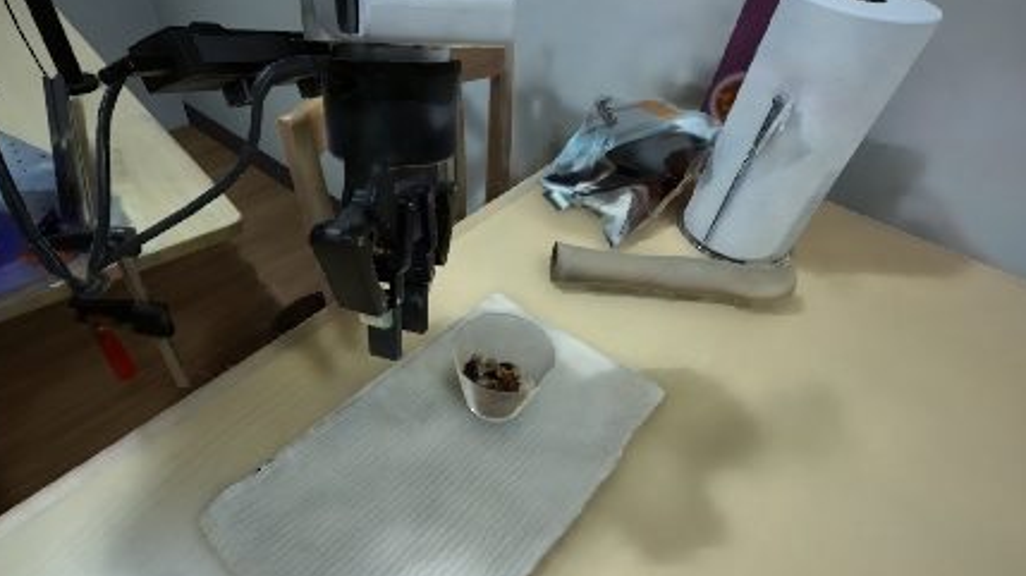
gripper opening for the clear plastic cup	0.09 m
nearer of the snack bag located at column 603, row 132 and the clear plastic cup	the clear plastic cup
